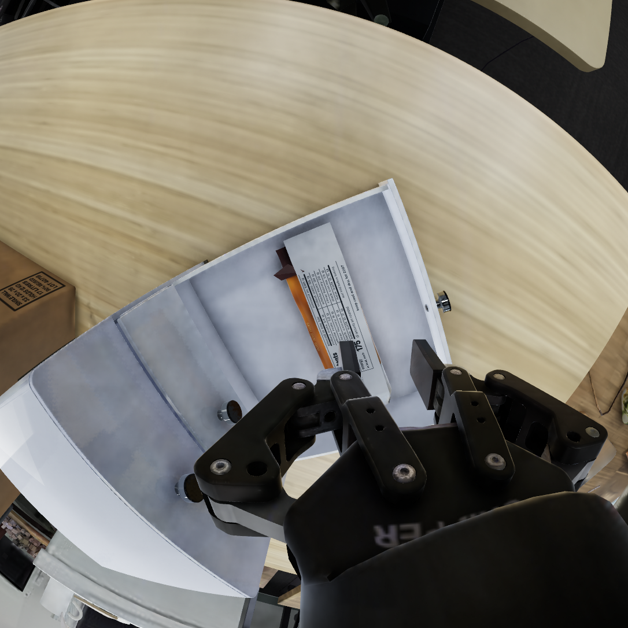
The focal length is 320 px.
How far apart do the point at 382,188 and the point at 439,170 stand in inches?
2.65

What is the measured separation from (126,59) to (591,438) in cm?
36.1

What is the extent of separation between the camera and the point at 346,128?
18.0cm

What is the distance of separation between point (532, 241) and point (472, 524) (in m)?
0.222

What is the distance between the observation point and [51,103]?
0.180 m

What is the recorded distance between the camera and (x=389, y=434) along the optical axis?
0.080 m

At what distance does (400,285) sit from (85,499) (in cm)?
22.2

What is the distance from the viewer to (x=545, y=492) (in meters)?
0.058

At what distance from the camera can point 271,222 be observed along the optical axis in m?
0.209

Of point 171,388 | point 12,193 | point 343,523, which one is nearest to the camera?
point 343,523

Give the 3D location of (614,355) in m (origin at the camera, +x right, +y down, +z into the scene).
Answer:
(0.417, 0.052, 0.295)

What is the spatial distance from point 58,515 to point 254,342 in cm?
19.7

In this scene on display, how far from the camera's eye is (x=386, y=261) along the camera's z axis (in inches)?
7.97

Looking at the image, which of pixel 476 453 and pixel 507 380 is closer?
pixel 476 453

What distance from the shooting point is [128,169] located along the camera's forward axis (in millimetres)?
202

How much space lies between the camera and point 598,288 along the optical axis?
0.622ft

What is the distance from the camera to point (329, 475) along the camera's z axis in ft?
0.248

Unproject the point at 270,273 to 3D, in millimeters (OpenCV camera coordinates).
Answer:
(-30, -28, 215)

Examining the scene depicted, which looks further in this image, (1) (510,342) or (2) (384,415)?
(1) (510,342)

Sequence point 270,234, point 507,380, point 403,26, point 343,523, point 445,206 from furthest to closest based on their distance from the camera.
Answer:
point 403,26 → point 445,206 → point 270,234 → point 507,380 → point 343,523

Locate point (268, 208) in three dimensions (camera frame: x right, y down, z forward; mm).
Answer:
(-31, -72, 206)

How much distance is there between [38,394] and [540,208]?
29.5 cm

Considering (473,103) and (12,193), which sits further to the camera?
(12,193)
